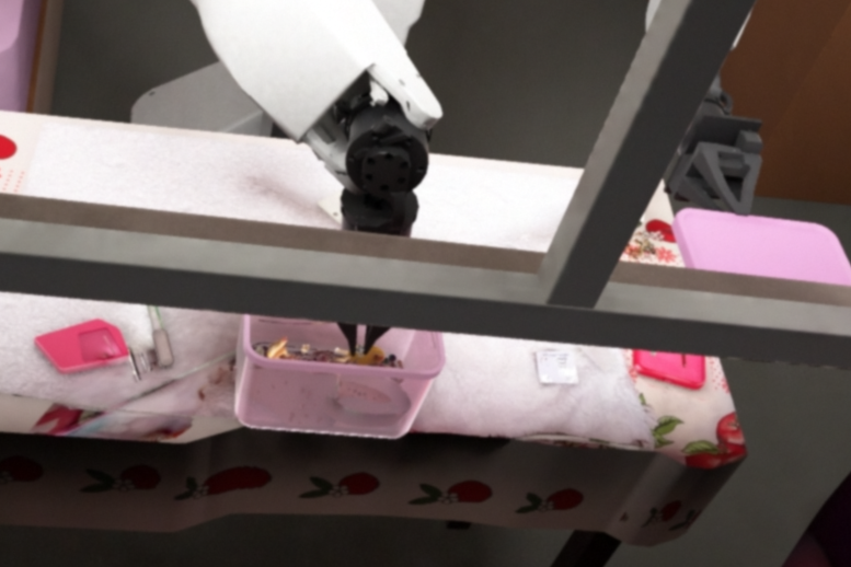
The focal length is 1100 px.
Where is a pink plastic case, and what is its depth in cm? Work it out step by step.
Location: (104, 337)
Edges: (47, 358), (122, 336)
Apparent span = sqrt((122 - 47)^2 + (358 - 336)^2) = 78 px
Physical span ≈ 7.0 cm
Depth = focal length * physical span / apparent span = 1100 * 7.0 / 78 = 98.7 cm
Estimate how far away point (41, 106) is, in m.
2.05
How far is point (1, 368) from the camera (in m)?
0.98
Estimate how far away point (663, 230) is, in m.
1.30
